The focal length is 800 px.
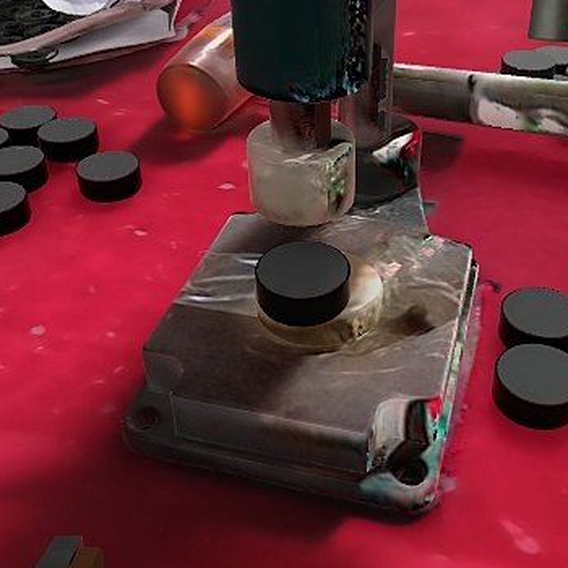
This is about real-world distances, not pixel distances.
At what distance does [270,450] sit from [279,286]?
0.06m

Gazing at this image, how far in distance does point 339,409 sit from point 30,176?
255 mm

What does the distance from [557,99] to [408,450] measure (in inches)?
9.66

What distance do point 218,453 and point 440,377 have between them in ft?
0.27

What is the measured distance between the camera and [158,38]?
0.62 metres

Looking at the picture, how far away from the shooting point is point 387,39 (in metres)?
0.34

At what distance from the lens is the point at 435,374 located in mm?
280

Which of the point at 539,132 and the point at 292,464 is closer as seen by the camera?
the point at 292,464

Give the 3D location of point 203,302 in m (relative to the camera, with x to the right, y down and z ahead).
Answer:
(-0.031, 0.007, 0.317)

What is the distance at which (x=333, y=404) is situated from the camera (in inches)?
10.64

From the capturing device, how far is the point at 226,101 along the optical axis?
481mm

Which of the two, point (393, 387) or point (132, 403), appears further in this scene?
point (132, 403)

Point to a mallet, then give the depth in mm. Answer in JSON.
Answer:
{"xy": [461, 91], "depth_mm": 449}

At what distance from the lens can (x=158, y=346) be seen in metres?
0.30

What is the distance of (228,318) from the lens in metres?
0.31

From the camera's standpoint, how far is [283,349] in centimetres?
29.3

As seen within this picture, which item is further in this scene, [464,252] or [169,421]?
[464,252]

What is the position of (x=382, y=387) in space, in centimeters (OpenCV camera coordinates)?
(3.4, 3.6, 27.6)
